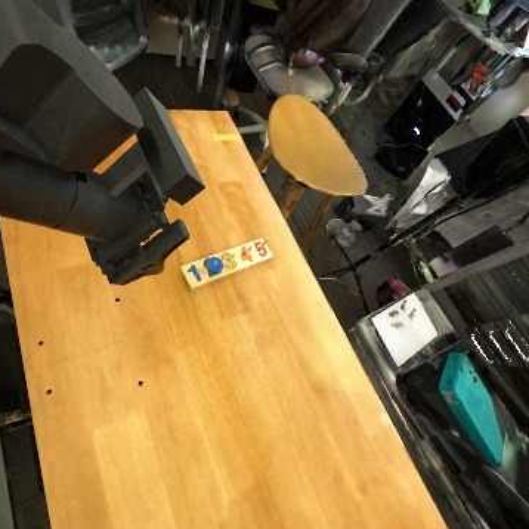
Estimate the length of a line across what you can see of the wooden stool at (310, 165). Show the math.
Physical size: about 29.4 cm
Edge pixels: (283, 180), (348, 146)
Size in pixels = sqrt((348 - 283)^2 + (180 - 146)^2) = 73 px
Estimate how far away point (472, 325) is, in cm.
122.6
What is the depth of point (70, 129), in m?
0.141
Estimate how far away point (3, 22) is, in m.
0.115
